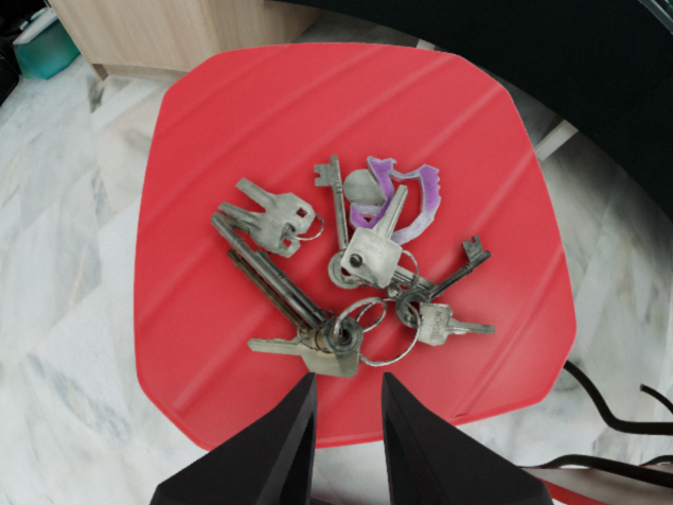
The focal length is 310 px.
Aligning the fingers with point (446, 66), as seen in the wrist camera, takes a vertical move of 0.162 metres up.
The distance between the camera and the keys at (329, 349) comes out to 0.140 metres.
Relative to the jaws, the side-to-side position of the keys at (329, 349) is 0.009 metres left.
